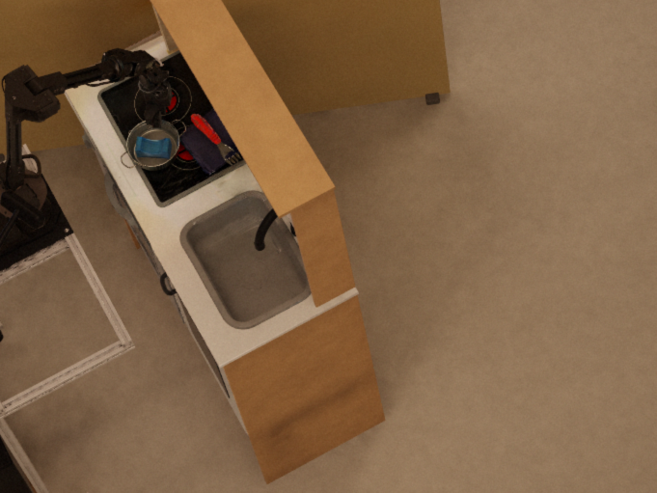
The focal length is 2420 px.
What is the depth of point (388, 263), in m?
5.09
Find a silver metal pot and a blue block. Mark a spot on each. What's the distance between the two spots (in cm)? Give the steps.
Silver metal pot: pixel (132, 137), depth ≈ 449.4 cm
Blue block: pixel (145, 150), depth ≈ 447.4 cm
Offset in the image plane ≈ 3.5 cm
Depth offset = 449.4 − 447.4 = 2.0 cm
Straight-line distance = √(offset in the image plane² + depth offset²) = √(3.5² + 2.0²) = 4.0 cm
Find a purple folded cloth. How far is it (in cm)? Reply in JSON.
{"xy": [190, 137], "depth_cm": 448.4}
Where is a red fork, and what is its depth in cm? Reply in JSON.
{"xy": [203, 126], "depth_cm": 447.8}
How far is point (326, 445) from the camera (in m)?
4.88
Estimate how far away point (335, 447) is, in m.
4.91
